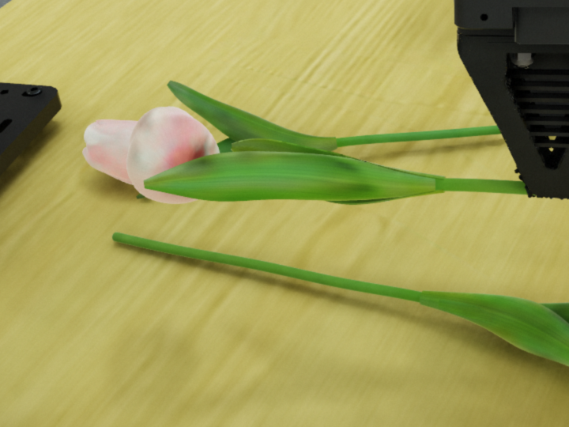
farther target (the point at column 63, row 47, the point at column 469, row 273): the point at column 63, row 47
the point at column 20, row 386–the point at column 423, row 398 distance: 17.9 cm
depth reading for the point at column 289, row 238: 55.6 cm
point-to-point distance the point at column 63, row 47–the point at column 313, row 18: 17.0 cm
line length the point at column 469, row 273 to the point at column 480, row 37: 16.6 cm
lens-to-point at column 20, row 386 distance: 49.9 cm
